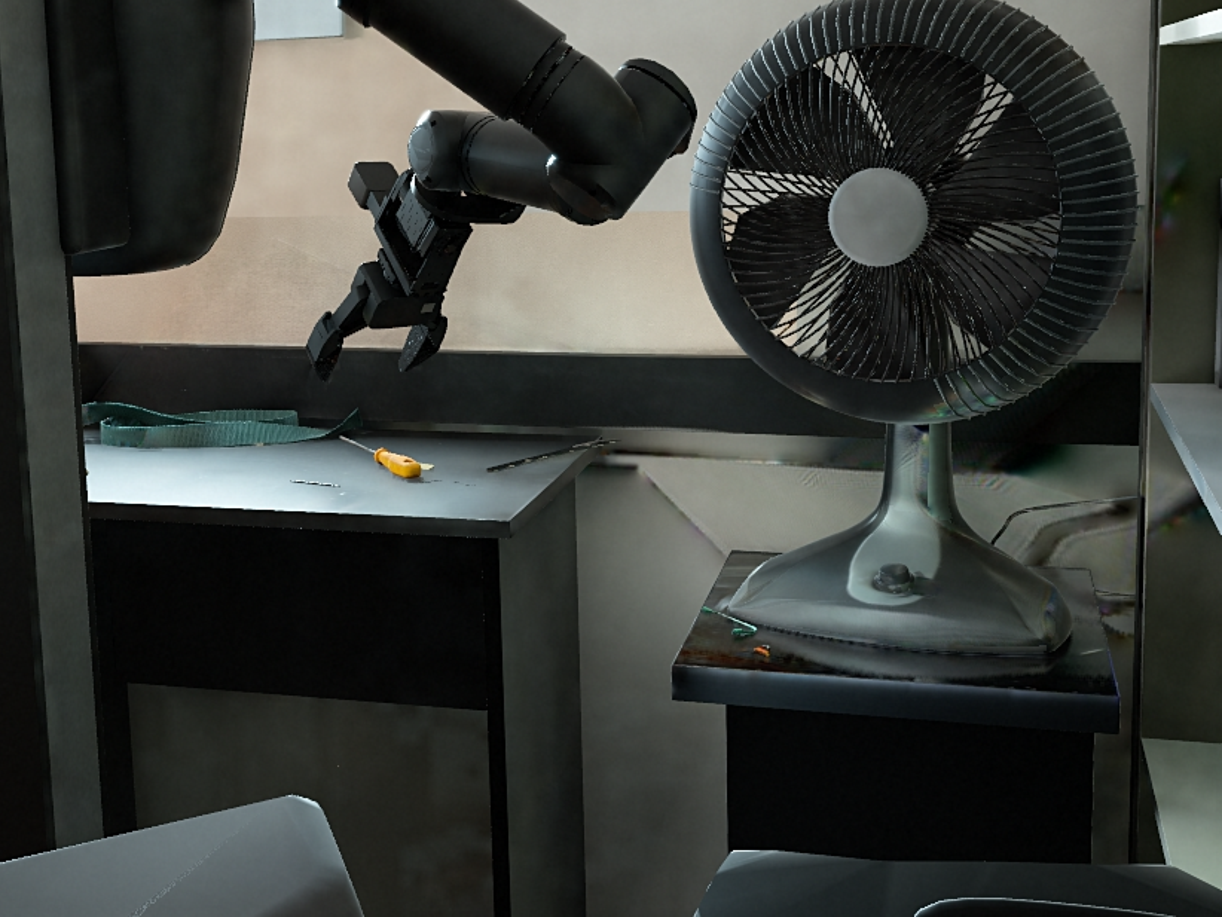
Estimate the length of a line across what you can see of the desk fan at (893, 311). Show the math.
Physical size: about 35.8 cm
Endpoints: (701, 280), (1087, 344)
Size in pixels = sqrt((1087 - 701)^2 + (344 - 280)^2) = 391 px
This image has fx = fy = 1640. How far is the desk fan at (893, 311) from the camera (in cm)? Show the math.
Depth = focal length * physical size / size in pixels = 1640 * 35.8 / 391 = 150.2 cm
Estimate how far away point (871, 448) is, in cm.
184.2
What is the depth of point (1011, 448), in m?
1.796
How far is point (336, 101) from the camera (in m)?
1.976
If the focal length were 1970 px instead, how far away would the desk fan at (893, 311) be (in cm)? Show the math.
Depth = focal length * physical size / size in pixels = 1970 * 35.8 / 391 = 180.4 cm
